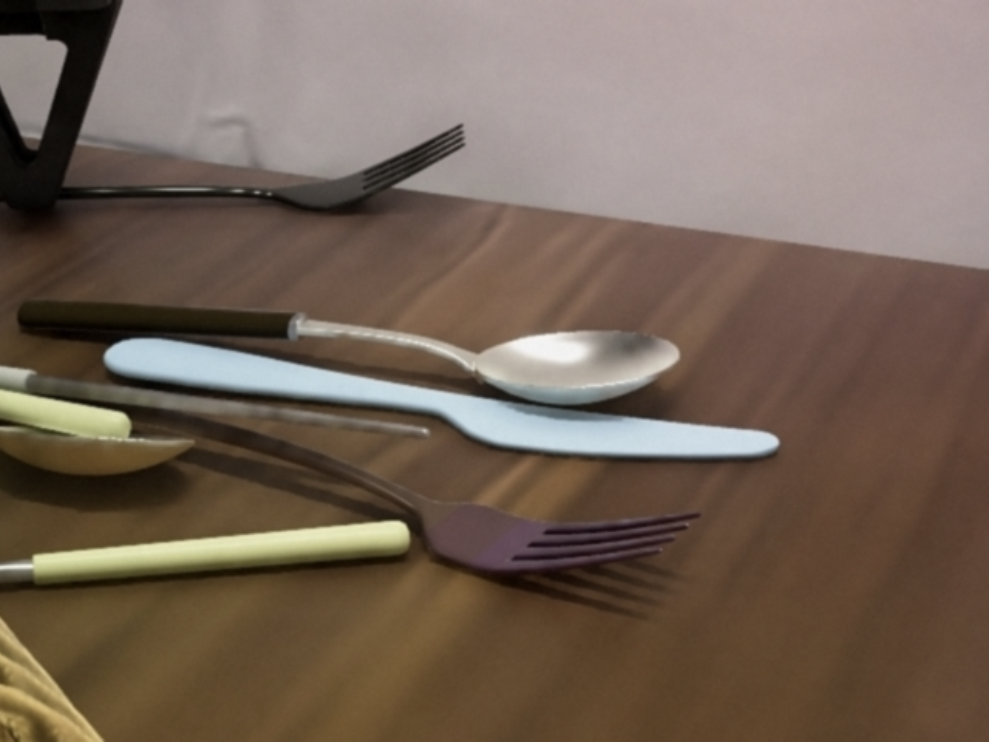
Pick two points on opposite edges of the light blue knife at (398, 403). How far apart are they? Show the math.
Physical size ≈ 16.5 cm
Edges: (103, 358), (747, 457)
Apparent size = √((747 - 103)² + (457 - 358)²) = 652 px
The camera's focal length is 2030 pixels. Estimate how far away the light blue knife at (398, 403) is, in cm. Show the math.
Depth = focal length · physical size / apparent size = 2030 · 16.5 / 652 = 51.4 cm
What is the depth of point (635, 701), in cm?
38.6
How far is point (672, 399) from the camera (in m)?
0.51
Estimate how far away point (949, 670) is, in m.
0.39
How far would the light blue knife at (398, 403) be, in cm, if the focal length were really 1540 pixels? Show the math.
Depth = focal length · physical size / apparent size = 1540 · 16.5 / 652 = 39.0 cm
